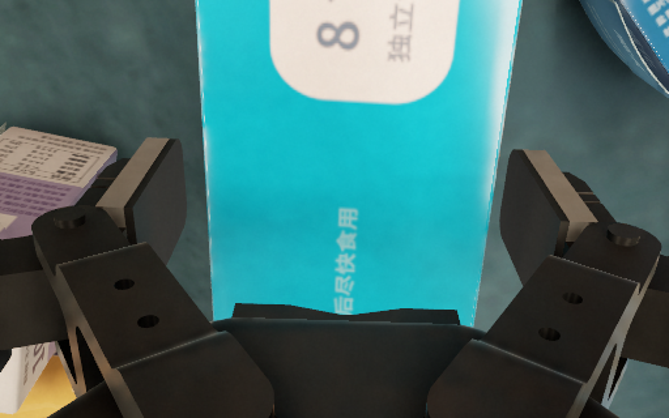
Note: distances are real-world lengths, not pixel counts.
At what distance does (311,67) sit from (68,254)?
4.9cm

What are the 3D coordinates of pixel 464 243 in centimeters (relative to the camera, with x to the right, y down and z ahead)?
(2.5, 0.7, 12.7)

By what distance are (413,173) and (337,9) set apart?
32 mm

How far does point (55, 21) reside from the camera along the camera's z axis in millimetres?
244

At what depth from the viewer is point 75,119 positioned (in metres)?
0.261

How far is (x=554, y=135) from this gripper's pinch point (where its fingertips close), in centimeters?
13.8

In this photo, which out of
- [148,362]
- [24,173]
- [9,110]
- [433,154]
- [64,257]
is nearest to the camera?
[148,362]

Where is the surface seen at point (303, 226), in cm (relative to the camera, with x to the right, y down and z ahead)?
(-0.6, 0.3, 12.7)

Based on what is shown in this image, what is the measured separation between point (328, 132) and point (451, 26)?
0.028 metres

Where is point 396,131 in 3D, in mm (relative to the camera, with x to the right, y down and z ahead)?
(11, -14, 117)

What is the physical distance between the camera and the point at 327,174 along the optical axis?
4.79 inches

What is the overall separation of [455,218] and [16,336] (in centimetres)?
7.9

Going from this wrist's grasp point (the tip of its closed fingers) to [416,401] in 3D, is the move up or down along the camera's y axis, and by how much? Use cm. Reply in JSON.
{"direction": "down", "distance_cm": 2.9}

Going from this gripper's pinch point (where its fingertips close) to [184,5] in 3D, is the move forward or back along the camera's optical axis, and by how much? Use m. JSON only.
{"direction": "forward", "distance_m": 0.086}

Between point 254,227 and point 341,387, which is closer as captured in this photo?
point 341,387

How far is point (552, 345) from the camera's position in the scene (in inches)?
2.95

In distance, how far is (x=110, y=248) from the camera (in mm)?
101

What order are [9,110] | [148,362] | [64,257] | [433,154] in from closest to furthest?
[148,362]
[64,257]
[433,154]
[9,110]

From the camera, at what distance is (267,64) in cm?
11.3

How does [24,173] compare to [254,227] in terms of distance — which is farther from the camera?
[24,173]

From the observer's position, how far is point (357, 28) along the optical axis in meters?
0.110

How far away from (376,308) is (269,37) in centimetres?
5.8

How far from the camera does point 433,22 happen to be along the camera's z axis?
10.9 centimetres

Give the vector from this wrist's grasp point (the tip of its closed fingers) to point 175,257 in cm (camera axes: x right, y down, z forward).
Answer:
(-7.2, 2.8, 13.4)

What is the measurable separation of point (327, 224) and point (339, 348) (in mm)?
46

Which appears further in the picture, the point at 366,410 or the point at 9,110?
the point at 9,110

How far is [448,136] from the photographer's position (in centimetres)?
11.7
